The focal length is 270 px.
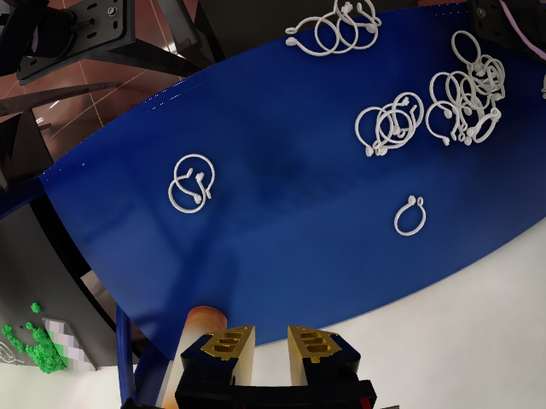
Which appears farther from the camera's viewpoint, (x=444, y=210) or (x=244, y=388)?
(x=444, y=210)

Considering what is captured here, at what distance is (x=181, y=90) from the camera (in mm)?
259

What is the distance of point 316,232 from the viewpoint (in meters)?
0.324

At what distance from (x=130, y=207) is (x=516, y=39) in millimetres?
571

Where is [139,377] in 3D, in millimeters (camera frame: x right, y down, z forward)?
(-240, 310, 366)

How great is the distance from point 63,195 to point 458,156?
0.547m

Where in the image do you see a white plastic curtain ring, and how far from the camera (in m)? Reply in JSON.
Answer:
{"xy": [171, 199], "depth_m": 0.300}

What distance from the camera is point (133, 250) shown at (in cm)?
33.3

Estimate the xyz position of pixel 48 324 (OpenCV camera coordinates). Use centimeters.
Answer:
(-49.9, 26.6, 39.8)

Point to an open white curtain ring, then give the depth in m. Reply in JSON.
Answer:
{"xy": [292, 40], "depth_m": 0.228}

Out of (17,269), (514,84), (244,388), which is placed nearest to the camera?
(244,388)

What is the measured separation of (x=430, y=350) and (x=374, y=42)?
0.382 meters

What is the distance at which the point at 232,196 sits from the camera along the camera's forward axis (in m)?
0.305

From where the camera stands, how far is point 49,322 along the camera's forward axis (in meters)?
0.395

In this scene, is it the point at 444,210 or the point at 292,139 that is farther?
the point at 444,210

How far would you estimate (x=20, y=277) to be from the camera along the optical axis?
0.359m

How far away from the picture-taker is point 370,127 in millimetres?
275

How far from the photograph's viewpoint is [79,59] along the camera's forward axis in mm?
238

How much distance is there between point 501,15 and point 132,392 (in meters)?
0.800
